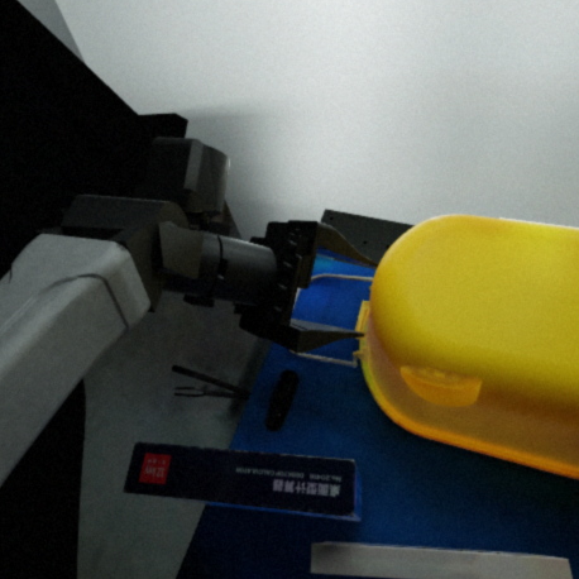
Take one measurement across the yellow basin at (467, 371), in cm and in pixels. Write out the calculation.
Physical size ≈ 22.4 cm
Opposite edges: (488, 454), (551, 225)
Apparent size = sqrt((551 - 488)^2 + (454 - 225)^2) = 238 px
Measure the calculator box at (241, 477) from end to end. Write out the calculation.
Physical size ≈ 17.8 cm
Opposite edges: (129, 465), (361, 491)
Apparent size = sqrt((361 - 129)^2 + (491 - 465)^2) = 233 px
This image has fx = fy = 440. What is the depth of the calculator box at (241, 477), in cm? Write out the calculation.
Depth = focal length * physical size / apparent size = 440 * 17.8 / 233 = 33.6 cm
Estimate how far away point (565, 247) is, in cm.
36.7
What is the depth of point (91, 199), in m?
0.291
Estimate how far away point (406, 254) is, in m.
0.390
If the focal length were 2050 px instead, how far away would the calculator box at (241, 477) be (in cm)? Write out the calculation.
Depth = focal length * physical size / apparent size = 2050 * 17.8 / 233 = 156.6 cm
